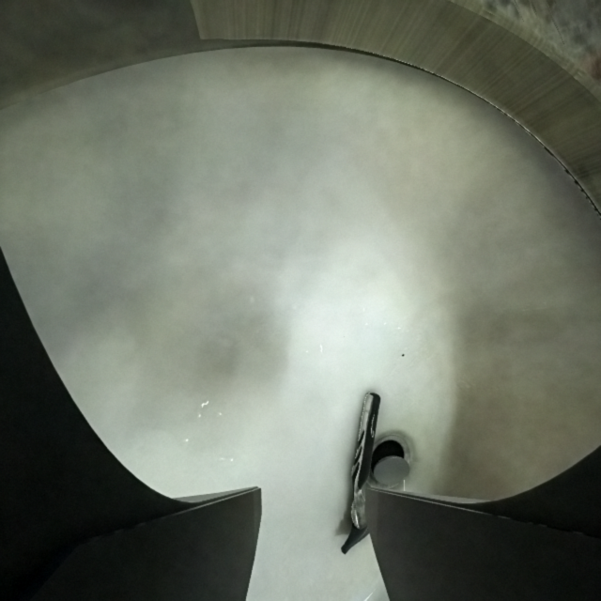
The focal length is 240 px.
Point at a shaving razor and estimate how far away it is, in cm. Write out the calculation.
Position in the image: (367, 439)
Endpoints: (354, 545), (376, 393)
Size in the image = sqrt((376 - 354)^2 + (545 - 393)^2) = 154 px
True size: about 13.2 cm
Distance from the camera = focal length * true size / size in the image = 240 * 13.2 / 154 = 20.6 cm
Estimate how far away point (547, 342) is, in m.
0.14
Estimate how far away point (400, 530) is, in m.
0.06
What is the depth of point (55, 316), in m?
0.11
